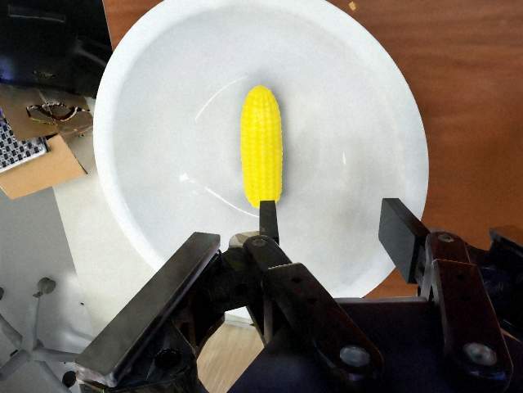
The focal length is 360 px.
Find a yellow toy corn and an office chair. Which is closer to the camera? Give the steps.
Yellow toy corn: pixel (263, 133), depth ≈ 24.4 cm
Office chair: pixel (38, 354), depth ≈ 167.6 cm
Compare the depths: 24.4 < 167.6
Closer: yellow toy corn
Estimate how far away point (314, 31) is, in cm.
18.8
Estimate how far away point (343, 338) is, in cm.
7.7
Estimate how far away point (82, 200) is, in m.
1.433
